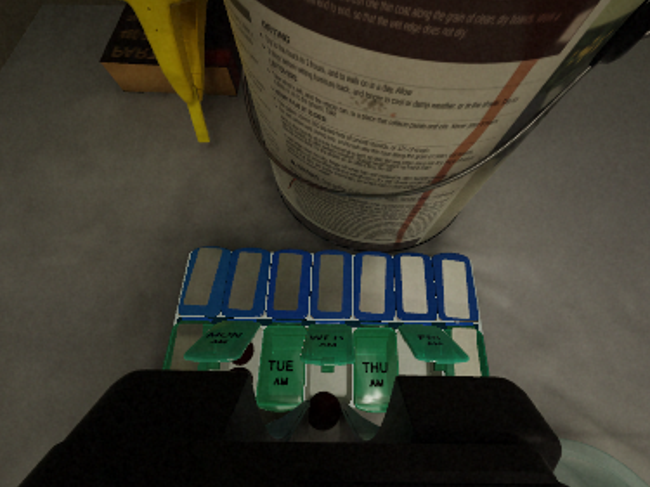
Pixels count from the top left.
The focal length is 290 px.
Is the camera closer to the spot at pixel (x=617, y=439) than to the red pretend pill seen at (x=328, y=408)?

no

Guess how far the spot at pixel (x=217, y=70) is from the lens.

Its depth is about 25.7 centimetres.

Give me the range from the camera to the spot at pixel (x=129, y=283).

It's 21.4 centimetres away.

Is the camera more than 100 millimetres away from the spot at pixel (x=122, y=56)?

yes

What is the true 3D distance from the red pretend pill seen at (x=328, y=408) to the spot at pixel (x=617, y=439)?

Roughly 19.1 centimetres in a straight line.

